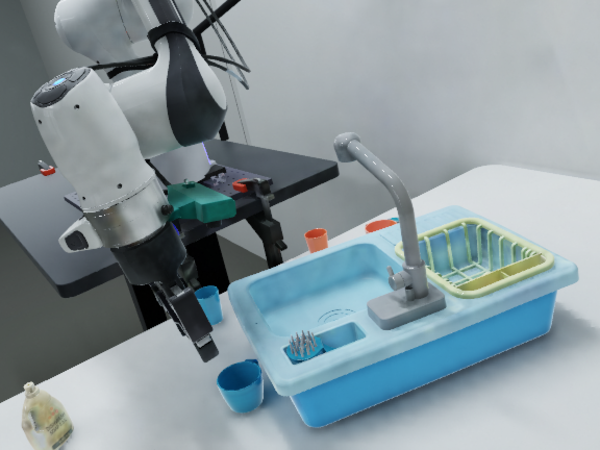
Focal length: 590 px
<question>What's nearer the camera in this picture, the light blue toy sink seen at column 341, row 296 or the small blue brush seen at column 304, row 351?</question>
<answer>small blue brush</answer>
<question>Estimate how far from the lens the beige bottle seen at column 57, row 427 is. (in cm)</question>
<answer>74.0</answer>
<question>Estimate the distance from the camera to the yellow dish rack seen at column 488, row 283. (in cm)</question>
<answer>72.2</answer>
<question>is the camera less than 30 cm away from the blue mug seen at column 233, row 383
Return a boolean.</question>
<answer>false</answer>
<question>camera to the point at column 353, row 430 distance pls
(in cm)</question>
<answer>67.0</answer>
<question>The point at column 380, row 78 or the point at column 569, row 295, which one's closer?</question>
<answer>point at column 569, row 295</answer>
